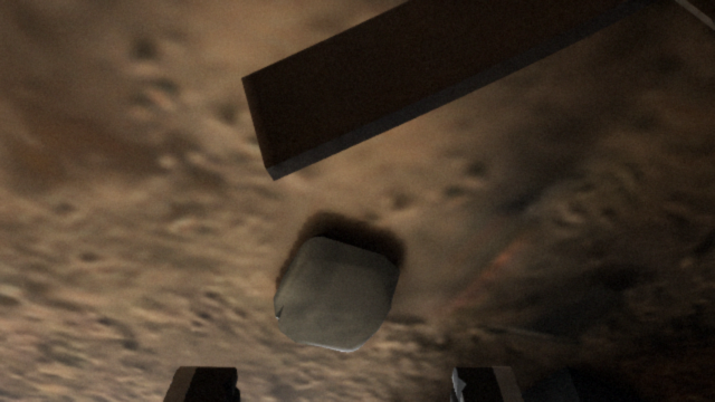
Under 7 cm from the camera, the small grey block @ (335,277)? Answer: no
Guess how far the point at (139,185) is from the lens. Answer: 14.4 cm
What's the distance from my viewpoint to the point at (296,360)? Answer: 20.2 cm
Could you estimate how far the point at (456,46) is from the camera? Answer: 6.9 cm
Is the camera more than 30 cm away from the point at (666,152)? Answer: no
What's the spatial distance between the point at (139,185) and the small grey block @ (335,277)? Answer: 6.4 cm
